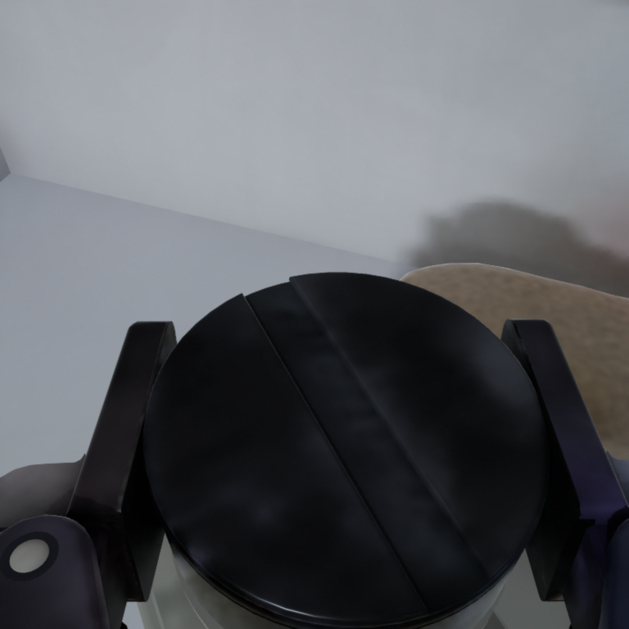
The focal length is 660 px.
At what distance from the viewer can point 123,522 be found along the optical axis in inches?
3.07

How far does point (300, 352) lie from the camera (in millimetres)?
97

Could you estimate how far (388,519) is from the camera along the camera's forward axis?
3.14 inches

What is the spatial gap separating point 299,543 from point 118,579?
0.081 ft

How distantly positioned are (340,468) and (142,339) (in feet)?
0.123

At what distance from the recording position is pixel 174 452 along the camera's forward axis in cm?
8.4

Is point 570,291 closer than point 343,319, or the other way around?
point 343,319

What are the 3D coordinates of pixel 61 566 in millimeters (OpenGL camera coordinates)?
(-26, -26, -68)

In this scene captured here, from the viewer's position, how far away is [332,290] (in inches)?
4.10

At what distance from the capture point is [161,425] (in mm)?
87

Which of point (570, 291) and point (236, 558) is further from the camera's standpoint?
point (570, 291)

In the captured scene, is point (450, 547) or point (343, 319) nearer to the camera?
point (450, 547)

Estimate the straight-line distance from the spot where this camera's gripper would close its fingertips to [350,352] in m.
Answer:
0.019

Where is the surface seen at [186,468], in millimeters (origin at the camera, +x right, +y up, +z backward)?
(-16, -19, -83)

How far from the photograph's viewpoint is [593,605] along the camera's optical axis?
77 millimetres

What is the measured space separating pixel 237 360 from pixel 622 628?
0.056 m

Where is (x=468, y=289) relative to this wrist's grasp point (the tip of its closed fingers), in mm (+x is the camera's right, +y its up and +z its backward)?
(73, 19, -214)

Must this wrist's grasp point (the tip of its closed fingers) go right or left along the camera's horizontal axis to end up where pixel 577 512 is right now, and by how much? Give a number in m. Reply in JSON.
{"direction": "right", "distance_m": 0.027}

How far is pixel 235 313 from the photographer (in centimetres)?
10.1

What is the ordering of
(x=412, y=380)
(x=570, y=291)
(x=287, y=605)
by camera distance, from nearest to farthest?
(x=287, y=605) < (x=412, y=380) < (x=570, y=291)

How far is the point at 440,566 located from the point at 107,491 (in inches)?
1.58

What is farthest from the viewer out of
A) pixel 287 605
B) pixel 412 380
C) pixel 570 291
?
pixel 570 291

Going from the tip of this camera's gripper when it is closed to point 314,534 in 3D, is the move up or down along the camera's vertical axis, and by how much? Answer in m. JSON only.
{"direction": "down", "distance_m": 0.020}

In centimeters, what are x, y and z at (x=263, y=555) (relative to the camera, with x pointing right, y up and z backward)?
(-0.6, -2.8, -7.5)

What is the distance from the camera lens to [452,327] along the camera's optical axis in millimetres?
99

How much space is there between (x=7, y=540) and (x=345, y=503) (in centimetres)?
3.8

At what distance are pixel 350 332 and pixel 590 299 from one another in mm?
258
